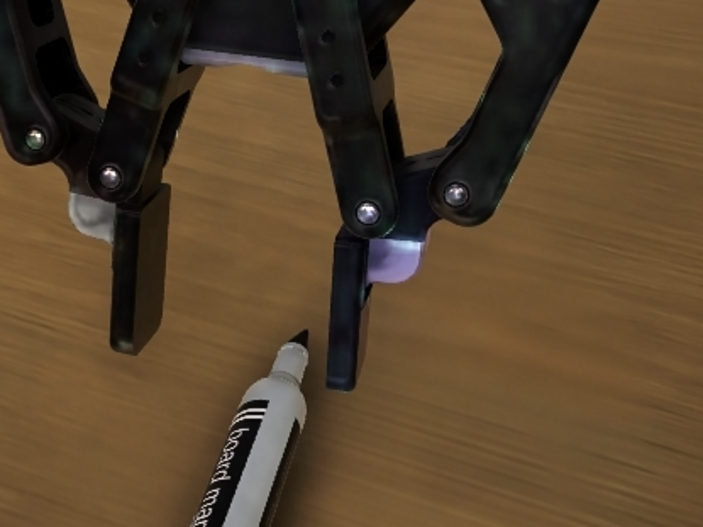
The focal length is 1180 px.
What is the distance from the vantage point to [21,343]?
0.334 m

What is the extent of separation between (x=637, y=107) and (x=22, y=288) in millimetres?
250

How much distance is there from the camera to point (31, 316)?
34.4 centimetres

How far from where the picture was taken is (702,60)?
507mm

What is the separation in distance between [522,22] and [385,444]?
125mm

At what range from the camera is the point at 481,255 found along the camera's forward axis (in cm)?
38.2

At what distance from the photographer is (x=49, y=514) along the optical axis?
0.283 m

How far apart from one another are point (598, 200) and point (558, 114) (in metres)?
0.062

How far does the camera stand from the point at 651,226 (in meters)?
0.401

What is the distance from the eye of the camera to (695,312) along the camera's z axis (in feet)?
1.192

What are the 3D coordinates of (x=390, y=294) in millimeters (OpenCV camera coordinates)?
(12, 9, 363)

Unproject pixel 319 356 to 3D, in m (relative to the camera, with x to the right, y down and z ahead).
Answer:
(-0.009, 0.026, 0.337)

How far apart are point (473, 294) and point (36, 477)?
14.4cm

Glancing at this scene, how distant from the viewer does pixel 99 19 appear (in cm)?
51.7

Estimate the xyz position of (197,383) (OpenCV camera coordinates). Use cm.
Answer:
(-4.3, 3.3, 32.4)

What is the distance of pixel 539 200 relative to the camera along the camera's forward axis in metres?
0.410
